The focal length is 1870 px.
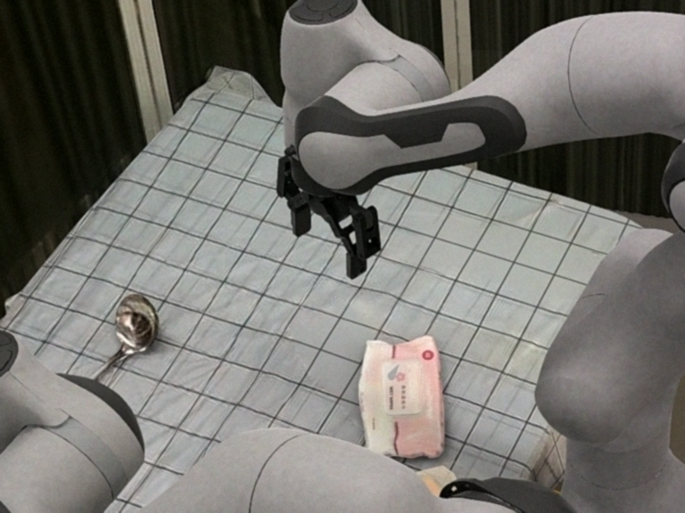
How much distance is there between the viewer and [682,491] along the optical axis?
80.01 inches

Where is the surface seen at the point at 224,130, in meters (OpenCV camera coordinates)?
(-0.166, -0.177, 2.634)

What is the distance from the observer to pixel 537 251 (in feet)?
7.97

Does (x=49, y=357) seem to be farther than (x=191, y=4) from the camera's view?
No

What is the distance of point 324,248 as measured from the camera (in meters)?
2.46

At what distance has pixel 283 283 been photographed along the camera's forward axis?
7.971ft

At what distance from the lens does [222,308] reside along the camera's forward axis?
7.906ft

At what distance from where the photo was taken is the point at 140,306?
2.38 meters

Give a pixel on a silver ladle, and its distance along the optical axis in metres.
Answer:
(136, 329), 2.387 metres

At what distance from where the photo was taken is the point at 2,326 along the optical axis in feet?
7.95

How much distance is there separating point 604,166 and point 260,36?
2.460ft

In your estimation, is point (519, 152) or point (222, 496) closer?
point (222, 496)

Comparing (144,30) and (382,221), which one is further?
(144,30)

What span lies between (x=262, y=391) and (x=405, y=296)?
0.753 feet

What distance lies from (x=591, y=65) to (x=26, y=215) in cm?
153.2

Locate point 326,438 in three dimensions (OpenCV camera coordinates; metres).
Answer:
(-0.011, 0.133, 1.370)

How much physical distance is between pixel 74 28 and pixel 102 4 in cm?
6.0

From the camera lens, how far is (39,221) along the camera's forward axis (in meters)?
2.98
